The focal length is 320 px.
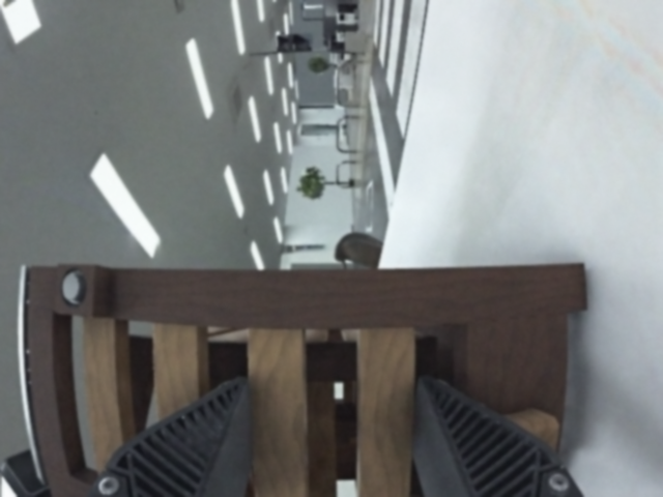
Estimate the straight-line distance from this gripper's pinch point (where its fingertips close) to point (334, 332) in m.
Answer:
0.136

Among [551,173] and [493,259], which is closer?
[551,173]

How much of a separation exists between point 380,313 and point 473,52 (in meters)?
0.182

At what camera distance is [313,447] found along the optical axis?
10.5 cm

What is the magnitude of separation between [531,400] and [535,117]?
0.384ft

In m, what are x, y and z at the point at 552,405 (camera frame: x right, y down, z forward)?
(0.074, 0.052, 0.082)

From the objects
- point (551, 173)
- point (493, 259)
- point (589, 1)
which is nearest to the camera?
point (589, 1)

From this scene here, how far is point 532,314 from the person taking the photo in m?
0.088

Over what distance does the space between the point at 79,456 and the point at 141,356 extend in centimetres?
5.6

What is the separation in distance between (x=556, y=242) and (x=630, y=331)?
51 mm

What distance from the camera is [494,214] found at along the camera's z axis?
16.7cm

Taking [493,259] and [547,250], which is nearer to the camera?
[547,250]

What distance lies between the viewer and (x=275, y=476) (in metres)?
0.080

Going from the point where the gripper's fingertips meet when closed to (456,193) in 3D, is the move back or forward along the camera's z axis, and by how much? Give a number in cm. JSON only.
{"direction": "forward", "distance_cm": 13.4}

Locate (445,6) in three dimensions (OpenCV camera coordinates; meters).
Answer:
(0.091, -0.193, 0.197)

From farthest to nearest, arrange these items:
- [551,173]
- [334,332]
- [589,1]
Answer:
[334,332] → [551,173] → [589,1]

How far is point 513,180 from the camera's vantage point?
0.144m

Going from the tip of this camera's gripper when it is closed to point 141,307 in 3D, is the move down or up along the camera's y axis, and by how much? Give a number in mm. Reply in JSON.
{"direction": "up", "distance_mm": 29}

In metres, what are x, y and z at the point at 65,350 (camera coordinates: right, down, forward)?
(-0.104, 0.040, 0.092)

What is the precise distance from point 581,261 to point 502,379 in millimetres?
54

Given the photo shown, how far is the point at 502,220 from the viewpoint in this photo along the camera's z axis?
158 mm

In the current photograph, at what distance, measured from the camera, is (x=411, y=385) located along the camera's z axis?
86 millimetres

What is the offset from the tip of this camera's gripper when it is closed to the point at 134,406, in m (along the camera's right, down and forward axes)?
(-0.081, 0.017, 0.013)

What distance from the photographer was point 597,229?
0.086 metres

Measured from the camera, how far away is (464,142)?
0.667ft

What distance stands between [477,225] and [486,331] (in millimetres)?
121
